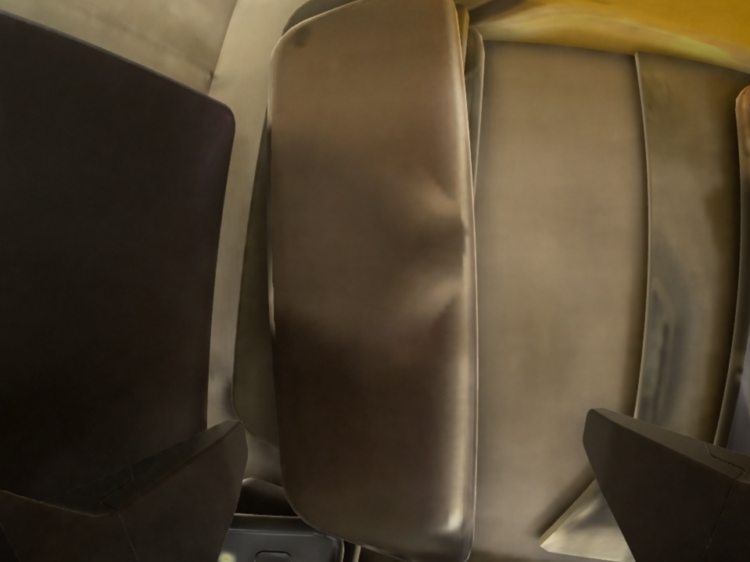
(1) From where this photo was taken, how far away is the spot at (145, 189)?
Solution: Roughly 9.5cm
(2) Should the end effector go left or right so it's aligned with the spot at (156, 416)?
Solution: Left
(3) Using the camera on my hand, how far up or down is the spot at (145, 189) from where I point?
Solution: Up: 6.1cm
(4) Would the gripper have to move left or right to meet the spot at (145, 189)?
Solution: Left
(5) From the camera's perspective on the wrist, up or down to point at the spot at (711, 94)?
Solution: Up
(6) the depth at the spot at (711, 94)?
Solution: Roughly 9.9cm
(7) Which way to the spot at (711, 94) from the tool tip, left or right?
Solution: Right
